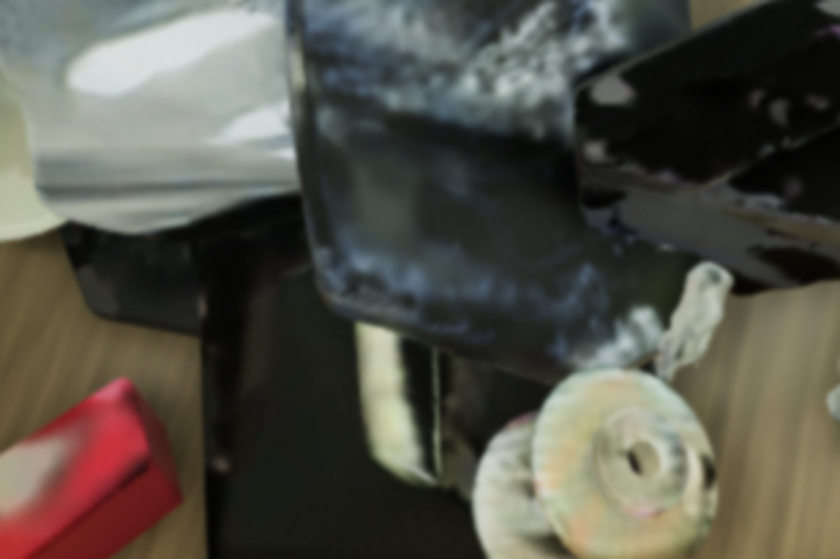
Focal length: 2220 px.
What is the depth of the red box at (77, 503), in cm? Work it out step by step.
True size ≈ 4.0 cm
Edges: (27, 436), (115, 553)
Apparent size = √((115 - 27)² + (553 - 436)²) = 146 px
Distance = focal length × true size / apparent size = 2220 × 4.0 / 146 = 60.8 cm
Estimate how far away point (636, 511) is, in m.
0.554
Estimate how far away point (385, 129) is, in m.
0.547
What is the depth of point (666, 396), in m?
0.580
